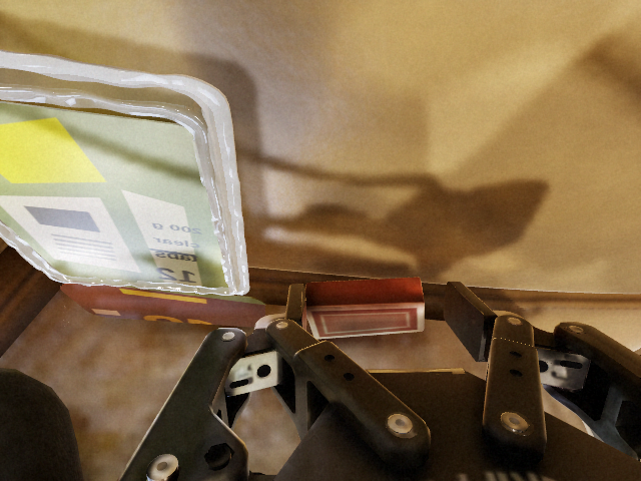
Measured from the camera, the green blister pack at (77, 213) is 100 mm away.
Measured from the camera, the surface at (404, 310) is 152 mm away.
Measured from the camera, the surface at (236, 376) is 107 mm away.
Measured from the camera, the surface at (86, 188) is 90 mm away.
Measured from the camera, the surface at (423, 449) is 64 mm away.
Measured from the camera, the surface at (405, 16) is 62 mm away.
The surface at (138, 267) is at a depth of 127 mm.
